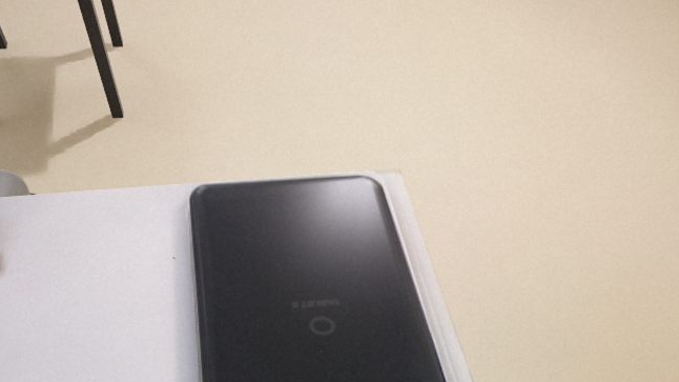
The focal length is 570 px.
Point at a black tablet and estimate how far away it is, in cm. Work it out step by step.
Position in the image: (280, 363)
Edges: (199, 351), (433, 335)
Size in the image = sqrt((433 - 199)^2 + (351 - 335)^2) = 235 px
Actual size: about 13.1 cm
Depth = focal length * actual size / size in the image = 570 * 13.1 / 235 = 31.8 cm
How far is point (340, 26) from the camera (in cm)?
174.4
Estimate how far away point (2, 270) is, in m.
0.33
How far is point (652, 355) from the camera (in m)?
1.25
